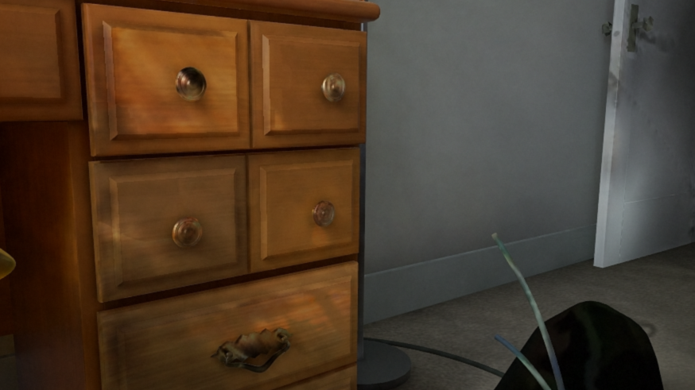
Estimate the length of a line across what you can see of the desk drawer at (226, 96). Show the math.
Physical size ≈ 14.0 cm
Edge pixels: (223, 17), (229, 150)
Apparent size = √((229 - 223)² + (150 - 17)²) = 133 px
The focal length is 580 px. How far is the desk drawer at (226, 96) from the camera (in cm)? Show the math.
Distance = focal length · physical size / apparent size = 580 · 14.0 / 133 = 61.1 cm
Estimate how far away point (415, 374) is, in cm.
129.7
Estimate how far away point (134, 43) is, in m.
0.553
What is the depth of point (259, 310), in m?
0.695
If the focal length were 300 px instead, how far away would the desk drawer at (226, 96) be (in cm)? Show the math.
Distance = focal length · physical size / apparent size = 300 · 14.0 / 133 = 31.6 cm
